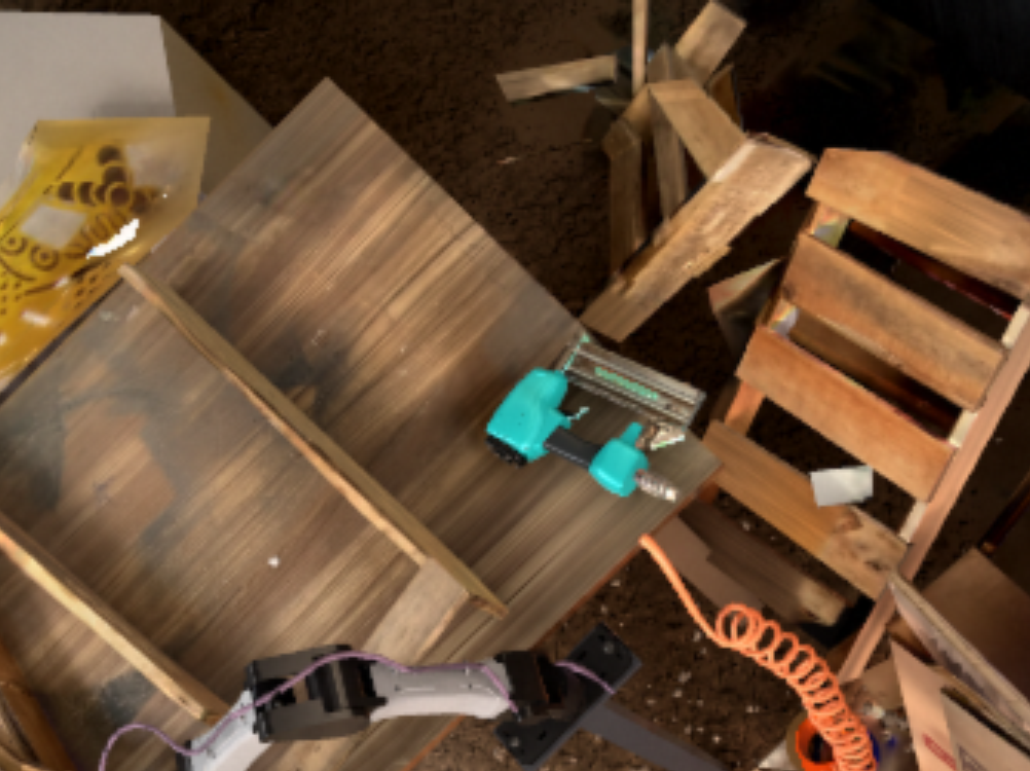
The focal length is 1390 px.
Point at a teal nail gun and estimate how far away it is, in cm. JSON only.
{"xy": [538, 430], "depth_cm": 191.9}
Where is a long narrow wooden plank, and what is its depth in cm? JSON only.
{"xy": [442, 596], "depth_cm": 184.2}
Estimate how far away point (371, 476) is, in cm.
207.9
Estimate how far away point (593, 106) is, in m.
3.151
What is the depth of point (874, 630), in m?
2.139
